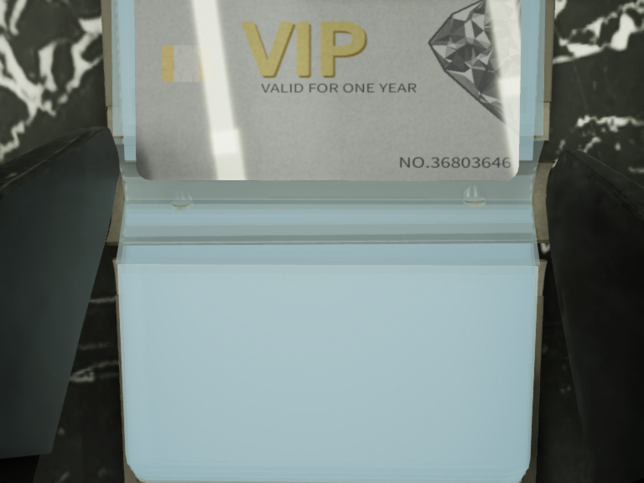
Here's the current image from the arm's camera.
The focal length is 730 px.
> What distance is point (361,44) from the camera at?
Roughly 16.1cm from the viewpoint.
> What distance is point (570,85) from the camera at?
Roughly 17.2cm from the viewpoint.
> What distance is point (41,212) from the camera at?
Roughly 11.9cm from the viewpoint.
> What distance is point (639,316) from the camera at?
Roughly 10.7cm from the viewpoint.
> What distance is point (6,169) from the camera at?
Roughly 11.8cm from the viewpoint.
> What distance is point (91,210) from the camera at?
Roughly 14.1cm from the viewpoint.
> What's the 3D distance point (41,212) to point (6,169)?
About 0.9cm, straight-line.
